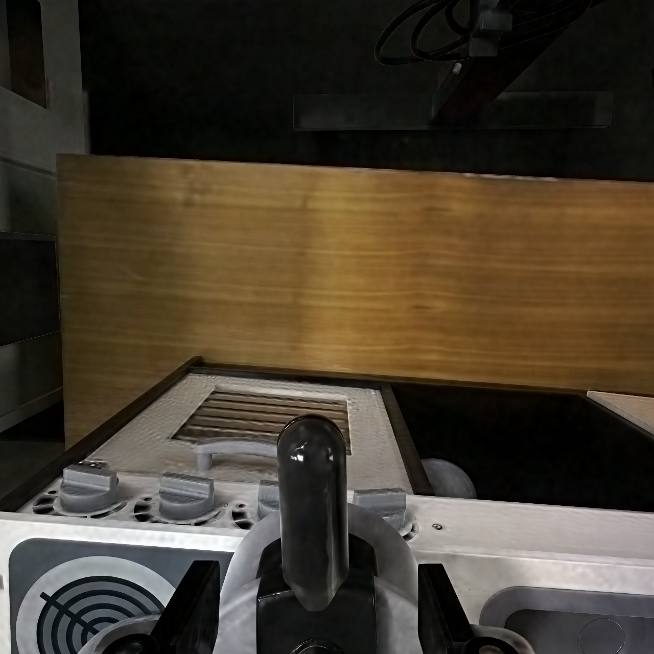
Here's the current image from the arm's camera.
Prompt: How far is the hob knob located at 187,497 from my fingertips? No need to be exact.
Response: approx. 0.23 metres

Prompt: If you want to line up with the point at 383,578, is it a left or a right move?
Response: right

Prompt: Please estimate the fingertips' distance from the point at 78,504. No need to be exact.
Response: approx. 0.27 metres

Prompt: How far are the tips of the gripper jaws from the point at 349,541? No need to be exact.
Response: approx. 0.10 metres

